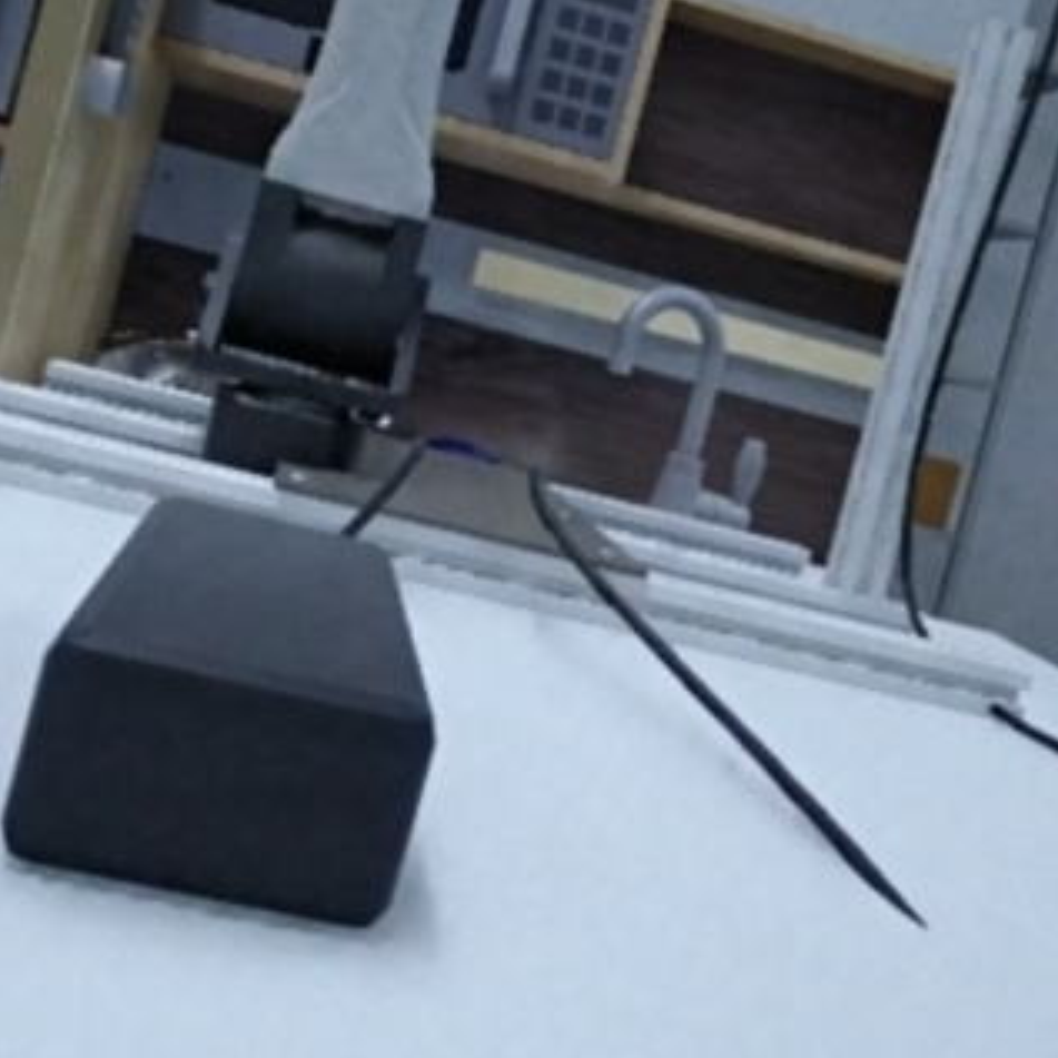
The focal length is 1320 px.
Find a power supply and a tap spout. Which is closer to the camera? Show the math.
Power supply: at (268, 715), depth ≈ 18.5 cm
Tap spout: at (702, 392), depth ≈ 103.8 cm
Depths: 18.5 < 103.8
Closer to the camera: power supply
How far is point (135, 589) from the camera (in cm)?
21.4
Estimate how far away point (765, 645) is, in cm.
46.5
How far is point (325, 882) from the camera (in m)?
0.187
